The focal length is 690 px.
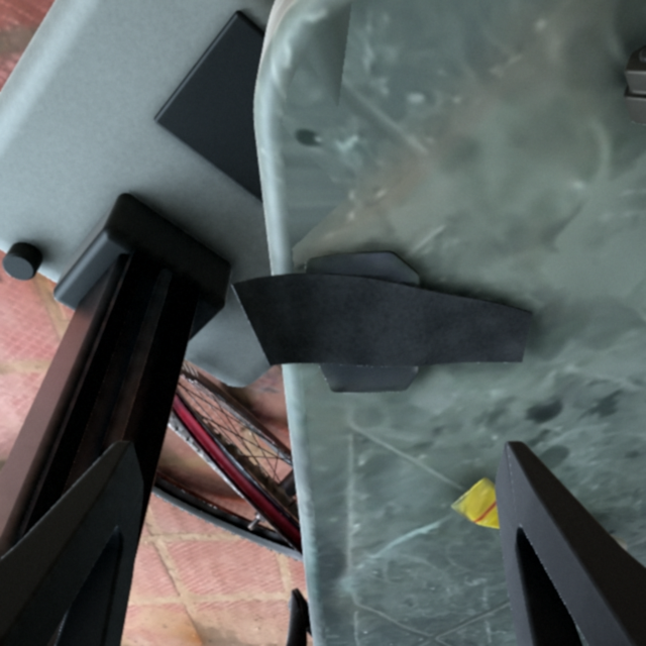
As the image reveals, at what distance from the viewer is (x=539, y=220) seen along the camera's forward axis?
227mm

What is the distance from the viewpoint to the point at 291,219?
225mm

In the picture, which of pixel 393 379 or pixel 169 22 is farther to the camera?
pixel 169 22

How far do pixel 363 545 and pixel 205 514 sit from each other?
1146 mm

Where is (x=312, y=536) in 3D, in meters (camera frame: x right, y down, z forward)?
(-0.005, 0.107, 0.348)

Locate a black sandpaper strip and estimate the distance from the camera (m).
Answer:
(494, 331), 0.254 m

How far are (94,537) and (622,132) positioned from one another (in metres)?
0.183

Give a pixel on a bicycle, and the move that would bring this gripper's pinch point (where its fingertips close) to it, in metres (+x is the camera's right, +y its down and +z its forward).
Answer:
(183, 415), offset (-0.172, 0.088, 0.728)

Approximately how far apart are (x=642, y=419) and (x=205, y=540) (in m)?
1.441

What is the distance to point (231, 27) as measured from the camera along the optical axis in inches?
26.34

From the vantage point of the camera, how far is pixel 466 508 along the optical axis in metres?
0.321

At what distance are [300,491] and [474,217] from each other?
163 millimetres

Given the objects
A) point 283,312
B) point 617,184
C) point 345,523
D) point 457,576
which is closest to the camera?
point 617,184

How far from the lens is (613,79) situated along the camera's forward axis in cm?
19.5

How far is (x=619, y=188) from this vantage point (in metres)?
0.219

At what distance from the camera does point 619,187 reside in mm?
219

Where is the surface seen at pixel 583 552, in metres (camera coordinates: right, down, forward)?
(0.035, 0.031, 0.094)

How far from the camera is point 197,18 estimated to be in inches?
26.41

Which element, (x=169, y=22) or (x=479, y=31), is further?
(x=169, y=22)
